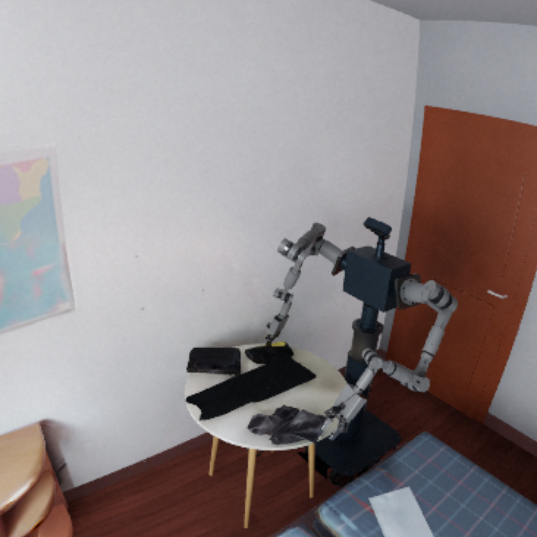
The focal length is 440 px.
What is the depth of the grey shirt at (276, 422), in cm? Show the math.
Real size ~ 30.7 cm
Edges: (252, 417), (321, 434)
Size in the image = sqrt((321 - 252)**2 + (434 - 417)**2) = 71 px
Distance = focal length * real size / size in the image = 440 * 30.7 / 71 = 190.3 cm
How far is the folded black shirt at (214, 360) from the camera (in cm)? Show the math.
Real size ~ 25.8 cm
Edges: (189, 360), (240, 360)
Size in the image = 240 - 189 = 51 px
Distance = focal length * real size / size in the image = 440 * 25.8 / 51 = 222.6 cm
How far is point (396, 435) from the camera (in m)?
2.493
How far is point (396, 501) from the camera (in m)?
1.704
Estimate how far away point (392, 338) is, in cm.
347.9
